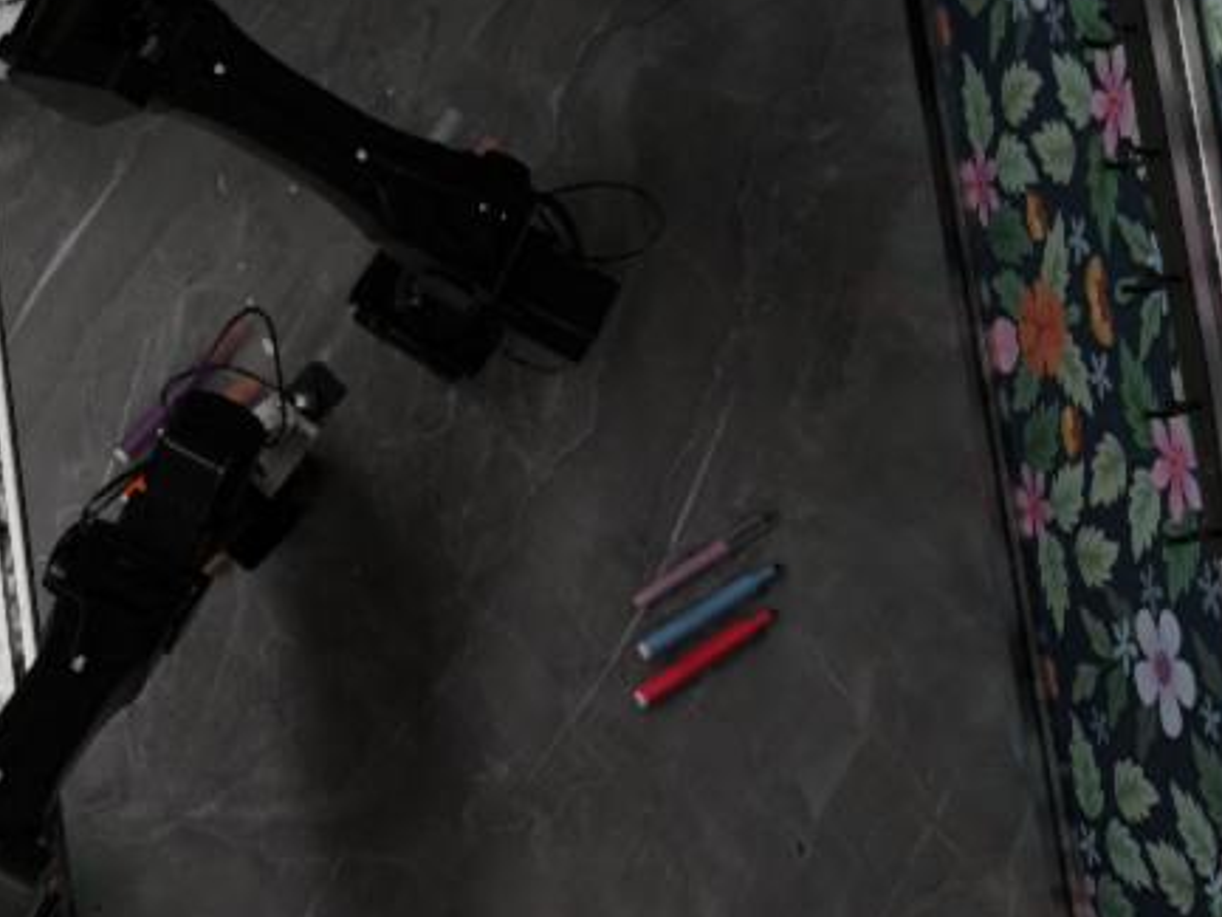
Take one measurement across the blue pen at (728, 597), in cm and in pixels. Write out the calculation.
Physical size ≈ 12.5 cm
Edge pixels: (640, 653), (781, 564)
Apparent size = √((781 - 640)² + (653 - 564)²) = 167 px
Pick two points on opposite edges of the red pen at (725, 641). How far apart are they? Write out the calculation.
Physical size ≈ 12.2 cm
Edge pixels: (638, 700), (774, 609)
Apparent size = √((774 - 638)² + (700 - 609)²) = 164 px
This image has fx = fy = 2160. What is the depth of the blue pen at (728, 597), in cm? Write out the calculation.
Distance from the camera = focal length × physical size / apparent size = 2160 × 12.5 / 167 = 161.7 cm
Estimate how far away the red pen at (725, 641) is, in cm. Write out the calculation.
Distance from the camera = focal length × physical size / apparent size = 2160 × 12.2 / 164 = 160.7 cm
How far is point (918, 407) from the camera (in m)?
1.63
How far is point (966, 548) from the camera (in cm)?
161.7
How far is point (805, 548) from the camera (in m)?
1.61
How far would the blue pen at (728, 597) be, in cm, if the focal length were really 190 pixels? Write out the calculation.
Distance from the camera = focal length × physical size / apparent size = 190 × 12.5 / 167 = 14.2 cm
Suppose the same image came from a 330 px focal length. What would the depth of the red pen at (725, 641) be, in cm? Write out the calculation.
Distance from the camera = focal length × physical size / apparent size = 330 × 12.2 / 164 = 24.5 cm
